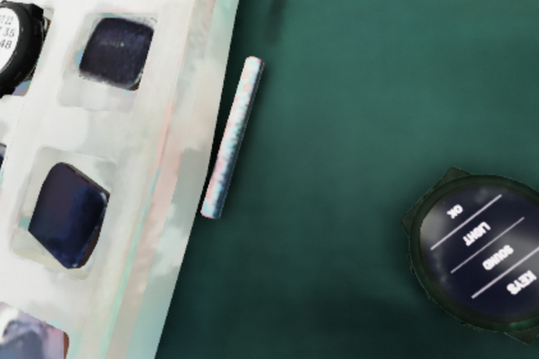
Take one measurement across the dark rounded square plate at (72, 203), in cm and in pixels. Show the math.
Actual span: about 4.1 cm
Edge pixels: (55, 258), (83, 172)
Span in the image = sqrt((83 - 55)^2 + (258 - 172)^2) = 90 px
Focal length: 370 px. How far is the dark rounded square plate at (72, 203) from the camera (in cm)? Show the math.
Distance = focal length * actual span / span in the image = 370 * 4.1 / 90 = 16.9 cm
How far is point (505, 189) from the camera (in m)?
0.134
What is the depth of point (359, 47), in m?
0.182
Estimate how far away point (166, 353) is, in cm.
18.2
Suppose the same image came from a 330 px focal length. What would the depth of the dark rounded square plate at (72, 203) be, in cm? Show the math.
Distance = focal length * actual span / span in the image = 330 * 4.1 / 90 = 15.0 cm
